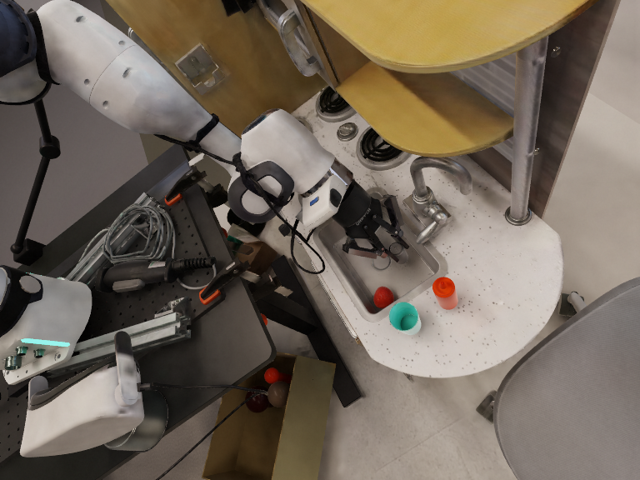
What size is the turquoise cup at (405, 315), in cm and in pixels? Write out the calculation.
Real size ≈ 5.2 cm
Edges: (405, 301), (405, 334)
Size in the image = 334 - 301 = 33 px
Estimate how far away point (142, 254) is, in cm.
77.3
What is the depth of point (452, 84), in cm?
53.1
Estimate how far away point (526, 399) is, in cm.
62.3
